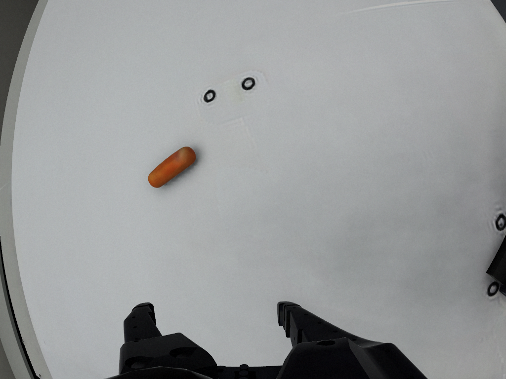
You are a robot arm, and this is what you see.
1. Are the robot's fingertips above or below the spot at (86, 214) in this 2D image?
below
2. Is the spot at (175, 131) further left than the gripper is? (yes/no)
yes
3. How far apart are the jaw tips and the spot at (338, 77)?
approx. 155 millimetres
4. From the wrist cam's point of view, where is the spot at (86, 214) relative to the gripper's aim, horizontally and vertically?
left 182 millimetres and up 36 millimetres
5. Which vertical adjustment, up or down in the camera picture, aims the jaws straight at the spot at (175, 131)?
up
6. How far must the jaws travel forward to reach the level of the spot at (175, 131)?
approx. 78 millimetres
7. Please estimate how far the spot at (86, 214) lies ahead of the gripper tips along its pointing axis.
approx. 118 millimetres
